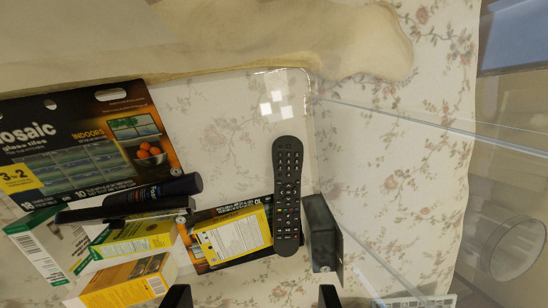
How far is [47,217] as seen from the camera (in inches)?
8.58

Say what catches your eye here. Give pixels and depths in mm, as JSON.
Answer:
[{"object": "flat black package", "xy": [139, 152], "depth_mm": 221}, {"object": "cream cloth", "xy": [305, 58], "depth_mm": 213}, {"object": "black remote", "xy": [285, 217], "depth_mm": 265}, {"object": "flat yellow box", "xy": [222, 242], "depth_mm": 269}, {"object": "slim yellow green box", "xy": [143, 233], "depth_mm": 242}, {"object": "orange box", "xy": [115, 281], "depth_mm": 259}]

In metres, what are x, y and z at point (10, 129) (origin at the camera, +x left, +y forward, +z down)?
(0.287, 0.184, -0.027)

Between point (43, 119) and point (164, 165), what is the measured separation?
125 millimetres

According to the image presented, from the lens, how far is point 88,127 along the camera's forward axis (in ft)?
0.651

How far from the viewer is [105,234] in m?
0.243

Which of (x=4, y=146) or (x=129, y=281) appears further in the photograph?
(x=129, y=281)

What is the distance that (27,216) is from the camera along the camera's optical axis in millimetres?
211

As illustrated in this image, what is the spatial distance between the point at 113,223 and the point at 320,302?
0.910 ft

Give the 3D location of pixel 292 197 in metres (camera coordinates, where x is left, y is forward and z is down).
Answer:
(-0.028, 0.262, 0.068)

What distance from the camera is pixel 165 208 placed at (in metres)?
0.224

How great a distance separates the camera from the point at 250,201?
0.276 m

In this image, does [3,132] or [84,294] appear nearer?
[3,132]

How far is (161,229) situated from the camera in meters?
0.248

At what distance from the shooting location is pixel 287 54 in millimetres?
203

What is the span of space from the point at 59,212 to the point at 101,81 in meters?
0.164

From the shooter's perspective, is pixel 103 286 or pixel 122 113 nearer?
pixel 122 113

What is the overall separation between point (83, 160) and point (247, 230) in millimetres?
233
